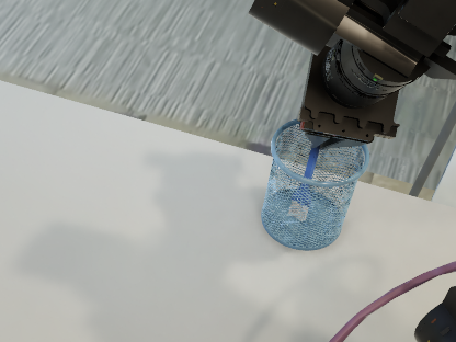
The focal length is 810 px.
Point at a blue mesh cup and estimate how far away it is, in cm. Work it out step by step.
Position in the image: (318, 231)
Endpoints: (269, 175), (349, 203)
Size in the image = √((349 − 269)² + (203 − 175)²) = 85 px
Physical size ≈ 7.8 cm
Distance = focal length × physical size ÷ size in the image = 810 × 7.8 ÷ 85 = 74.3 cm
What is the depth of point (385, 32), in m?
0.54
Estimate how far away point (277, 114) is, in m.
2.52
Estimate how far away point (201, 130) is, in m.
2.46
